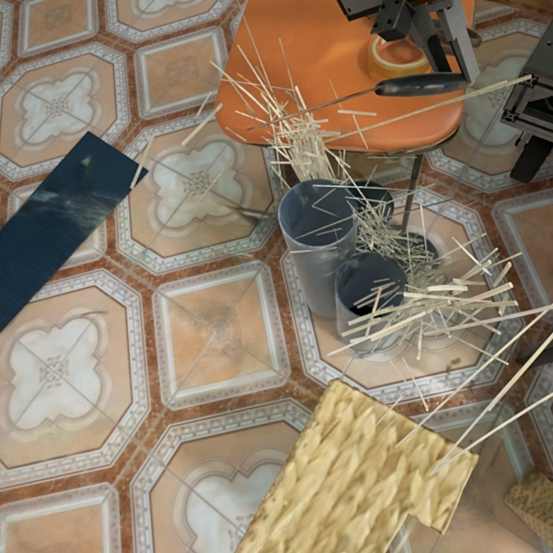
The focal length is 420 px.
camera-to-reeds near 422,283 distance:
59.3 cm
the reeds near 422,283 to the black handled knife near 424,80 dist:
31.0 cm
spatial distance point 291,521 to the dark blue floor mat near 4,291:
102.9 cm
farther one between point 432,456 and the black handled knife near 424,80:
point 432,456
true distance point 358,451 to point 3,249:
114.8 cm
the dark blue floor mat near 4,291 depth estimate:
114.9 cm
